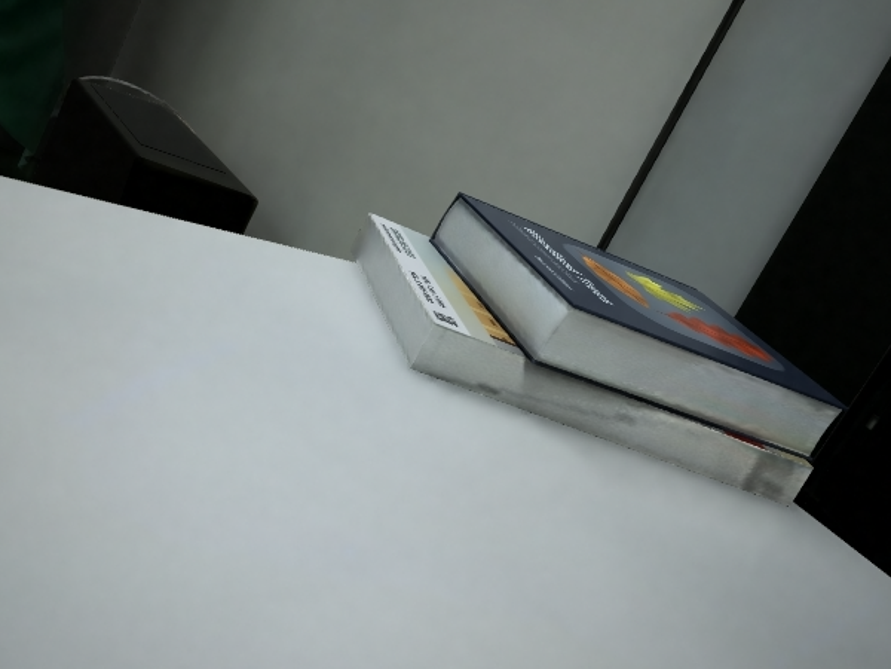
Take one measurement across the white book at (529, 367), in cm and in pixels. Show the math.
True size ≈ 28.8 cm
Edges: (358, 266), (727, 484)
Size in the image = sqrt((727 - 358)^2 + (484 - 266)^2) = 429 px
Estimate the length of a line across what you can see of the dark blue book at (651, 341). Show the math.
True size ≈ 29.0 cm
Edges: (441, 255), (835, 416)
Size in the image = sqrt((835 - 441)^2 + (416 - 255)^2) = 426 px
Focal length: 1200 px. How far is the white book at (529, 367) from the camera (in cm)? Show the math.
Depth = focal length * true size / size in the image = 1200 * 28.8 / 429 = 80.6 cm
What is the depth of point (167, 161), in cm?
182.0
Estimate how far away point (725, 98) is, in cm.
139.1
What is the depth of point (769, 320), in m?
1.278
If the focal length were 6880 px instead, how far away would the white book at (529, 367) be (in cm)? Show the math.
Depth = focal length * true size / size in the image = 6880 * 28.8 / 429 = 461.9 cm
